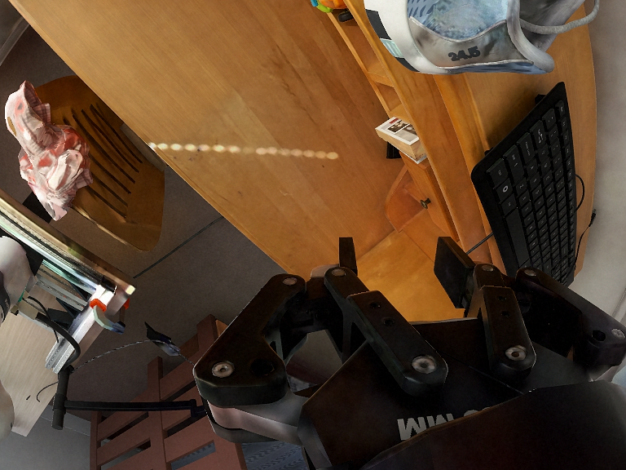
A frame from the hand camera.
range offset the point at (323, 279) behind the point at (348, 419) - 65 mm
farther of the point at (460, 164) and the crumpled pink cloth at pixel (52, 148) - the crumpled pink cloth at pixel (52, 148)
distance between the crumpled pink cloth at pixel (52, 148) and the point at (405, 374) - 616 mm
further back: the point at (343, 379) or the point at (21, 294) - the point at (21, 294)
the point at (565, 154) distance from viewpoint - 261 mm
